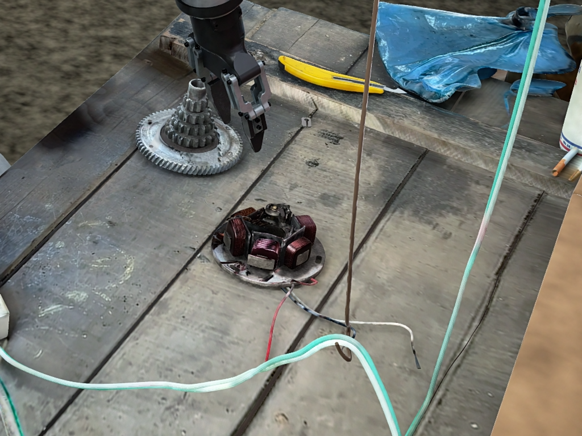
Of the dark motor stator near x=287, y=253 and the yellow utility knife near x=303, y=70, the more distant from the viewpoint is the yellow utility knife.
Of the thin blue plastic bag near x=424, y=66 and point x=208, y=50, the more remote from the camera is the thin blue plastic bag near x=424, y=66.
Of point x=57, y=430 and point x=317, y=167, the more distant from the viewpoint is point x=317, y=167.
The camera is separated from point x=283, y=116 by 1.89 metres.
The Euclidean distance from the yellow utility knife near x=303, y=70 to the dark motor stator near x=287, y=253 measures 0.37 metres.
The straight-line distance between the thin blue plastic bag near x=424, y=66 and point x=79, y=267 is 0.60 metres.
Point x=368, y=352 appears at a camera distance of 1.55 metres.
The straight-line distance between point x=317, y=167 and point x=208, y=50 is 0.31 metres.
